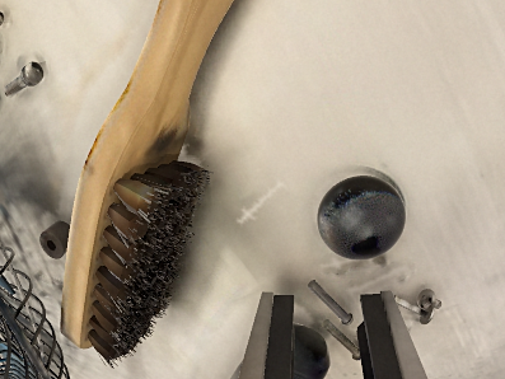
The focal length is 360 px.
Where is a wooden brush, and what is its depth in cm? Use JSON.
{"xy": [124, 199], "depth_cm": 9.0}
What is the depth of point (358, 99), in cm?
12.0
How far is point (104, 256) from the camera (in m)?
0.099
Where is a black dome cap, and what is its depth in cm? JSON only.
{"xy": [370, 224], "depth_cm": 12.2}
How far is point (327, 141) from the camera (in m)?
0.125
